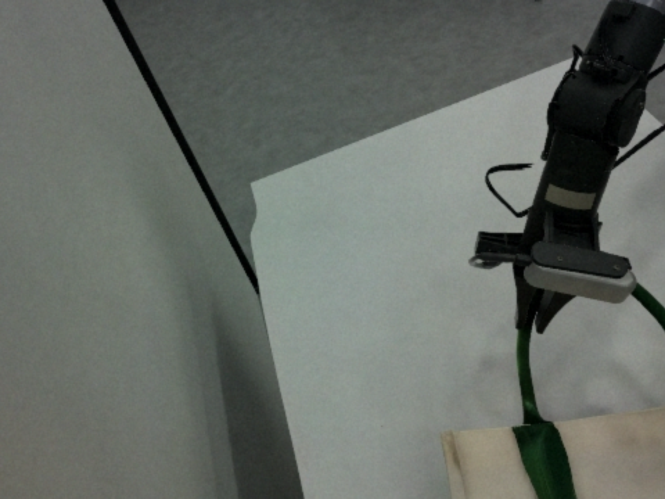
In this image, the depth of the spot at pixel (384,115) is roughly 253.4 centimeters.
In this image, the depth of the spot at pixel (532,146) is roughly 112.0 centimeters.
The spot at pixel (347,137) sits 250.5 centimeters from the camera.
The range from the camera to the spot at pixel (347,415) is 88.2 centimeters.
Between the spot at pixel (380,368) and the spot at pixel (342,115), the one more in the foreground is the spot at pixel (380,368).
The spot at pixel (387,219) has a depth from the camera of 109.5 centimeters.
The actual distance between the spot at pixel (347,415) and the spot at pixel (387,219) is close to 33.0 centimeters.
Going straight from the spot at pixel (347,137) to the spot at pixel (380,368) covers 167.5 centimeters.
